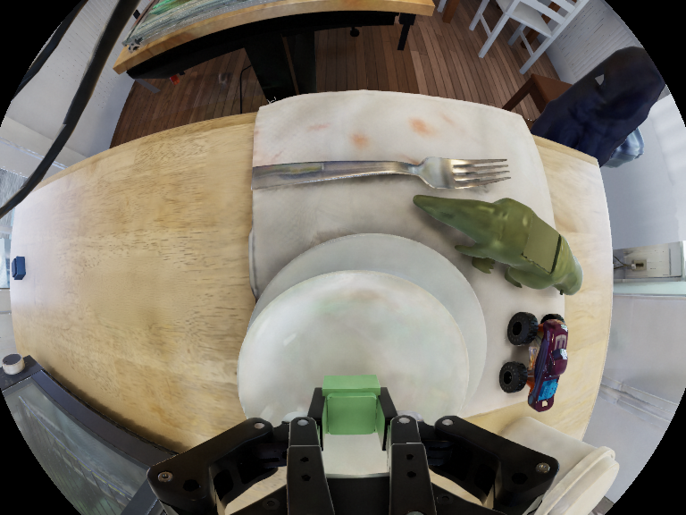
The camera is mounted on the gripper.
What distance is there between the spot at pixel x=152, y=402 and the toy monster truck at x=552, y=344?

My estimate is 35.4cm.

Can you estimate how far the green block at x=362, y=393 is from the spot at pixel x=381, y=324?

Around 5.7cm.

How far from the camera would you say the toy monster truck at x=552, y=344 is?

13.3cm, roughly.

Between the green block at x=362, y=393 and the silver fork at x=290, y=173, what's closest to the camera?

I'd say the green block.

